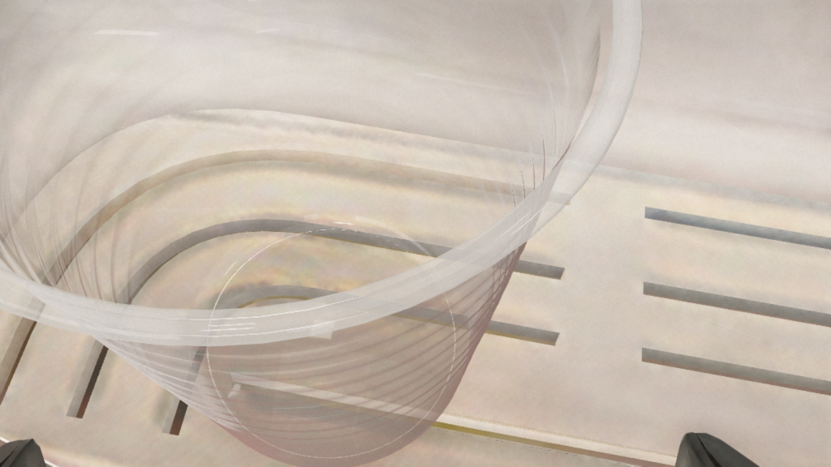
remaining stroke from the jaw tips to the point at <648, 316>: 1.9 inches.
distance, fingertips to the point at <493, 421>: 1.6 inches.
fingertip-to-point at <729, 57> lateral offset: Right 2.7 inches.
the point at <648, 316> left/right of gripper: Right.
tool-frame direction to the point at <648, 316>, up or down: Down.
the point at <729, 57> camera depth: 6.3 inches.
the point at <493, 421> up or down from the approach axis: Down.
